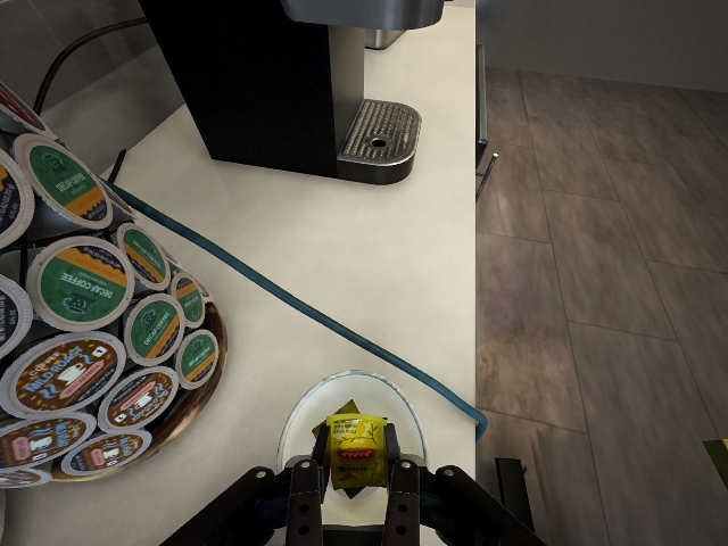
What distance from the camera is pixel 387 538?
0.305ft

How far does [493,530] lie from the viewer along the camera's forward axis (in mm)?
101

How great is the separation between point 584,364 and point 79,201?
153.2cm

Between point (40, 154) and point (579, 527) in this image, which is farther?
point (579, 527)

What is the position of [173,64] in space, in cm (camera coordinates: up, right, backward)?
(27.7, -25.3, -38.5)

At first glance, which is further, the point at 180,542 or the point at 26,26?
the point at 26,26

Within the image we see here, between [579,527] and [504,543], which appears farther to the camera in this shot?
[579,527]

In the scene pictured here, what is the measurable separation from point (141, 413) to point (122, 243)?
0.124 m

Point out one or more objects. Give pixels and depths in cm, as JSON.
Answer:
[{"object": "cable", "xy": [330, 322], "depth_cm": 25.1}]

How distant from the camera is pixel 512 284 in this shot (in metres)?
1.402

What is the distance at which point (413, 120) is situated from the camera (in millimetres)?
519

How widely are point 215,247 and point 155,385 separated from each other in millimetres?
111

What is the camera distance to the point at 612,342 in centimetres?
124.3

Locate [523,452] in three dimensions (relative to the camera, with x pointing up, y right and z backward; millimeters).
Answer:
(-623, 556, -1009)

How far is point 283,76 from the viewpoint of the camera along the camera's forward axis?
0.368 metres

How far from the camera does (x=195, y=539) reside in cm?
9.7

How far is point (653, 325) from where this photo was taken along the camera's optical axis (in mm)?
1292

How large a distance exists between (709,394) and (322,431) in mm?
1717
